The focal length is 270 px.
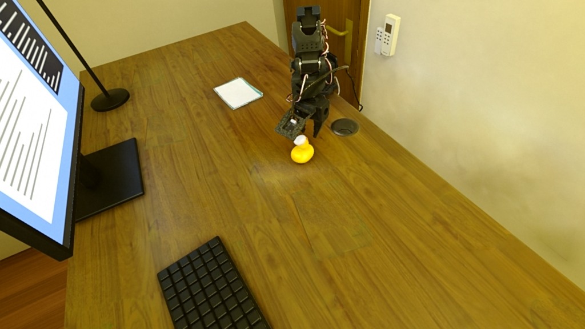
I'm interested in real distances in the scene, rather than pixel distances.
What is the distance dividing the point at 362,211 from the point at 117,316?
1.492 feet

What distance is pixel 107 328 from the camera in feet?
1.404

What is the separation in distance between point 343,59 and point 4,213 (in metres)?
1.496

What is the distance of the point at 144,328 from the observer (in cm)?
42.2

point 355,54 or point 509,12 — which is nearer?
point 509,12

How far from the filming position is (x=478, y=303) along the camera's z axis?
15.64 inches

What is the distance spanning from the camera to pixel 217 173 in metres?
0.626

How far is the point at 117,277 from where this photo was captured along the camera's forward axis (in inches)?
18.97

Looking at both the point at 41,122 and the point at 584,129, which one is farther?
the point at 584,129

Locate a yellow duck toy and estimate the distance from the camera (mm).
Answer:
[300,151], 604 mm

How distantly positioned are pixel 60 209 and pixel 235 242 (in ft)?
0.921

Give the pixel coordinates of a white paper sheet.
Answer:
(233, 95)

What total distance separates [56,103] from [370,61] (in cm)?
121.9

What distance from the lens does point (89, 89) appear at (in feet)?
3.152

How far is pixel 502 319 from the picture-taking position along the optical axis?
38.2 cm

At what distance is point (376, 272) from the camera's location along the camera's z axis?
442 millimetres

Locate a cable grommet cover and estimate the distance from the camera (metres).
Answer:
(350,125), 0.684 metres

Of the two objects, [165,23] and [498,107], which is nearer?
[498,107]

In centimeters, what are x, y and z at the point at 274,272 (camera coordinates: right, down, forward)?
(-3.1, 18.4, 45.9)

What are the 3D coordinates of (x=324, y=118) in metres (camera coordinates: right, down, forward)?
(0.063, -0.091, 0.535)
